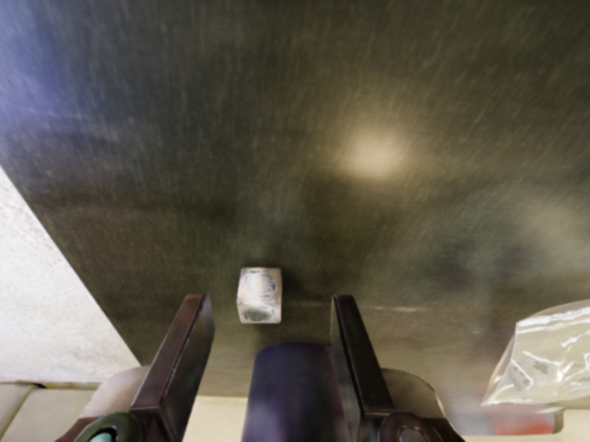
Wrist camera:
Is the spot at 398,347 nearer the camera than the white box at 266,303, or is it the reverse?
white box at 266,303

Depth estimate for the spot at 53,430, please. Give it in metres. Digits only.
1.087

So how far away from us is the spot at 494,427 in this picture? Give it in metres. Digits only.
0.302

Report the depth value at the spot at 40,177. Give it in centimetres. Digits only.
7.7

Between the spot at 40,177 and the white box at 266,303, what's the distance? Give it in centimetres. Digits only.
8.1

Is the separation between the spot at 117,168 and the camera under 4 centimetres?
nope

